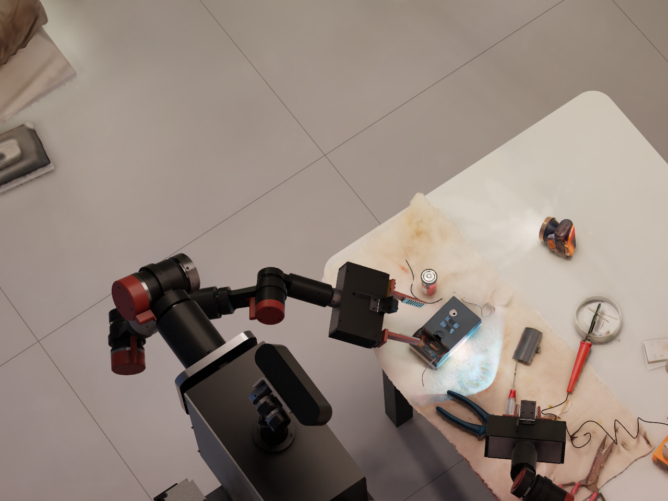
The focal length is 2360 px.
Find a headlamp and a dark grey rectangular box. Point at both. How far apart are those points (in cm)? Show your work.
Headlamp: pixel (562, 234), depth ≈ 451.0 cm
Dark grey rectangular box: pixel (448, 333), depth ≈ 447.0 cm
Difference in the image plane ≈ 28.9 cm
Depth difference = 451.0 - 447.0 = 4.0 cm
Total distance = √(difference in the image plane² + depth difference²) = √(28.9² + 4.0²) = 29.2 cm
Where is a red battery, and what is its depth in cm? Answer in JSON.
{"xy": [426, 282], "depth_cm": 449.2}
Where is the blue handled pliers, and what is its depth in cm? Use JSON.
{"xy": [473, 428], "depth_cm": 440.3}
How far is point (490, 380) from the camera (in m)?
4.46
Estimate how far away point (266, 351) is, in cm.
371.5
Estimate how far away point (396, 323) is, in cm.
451.9
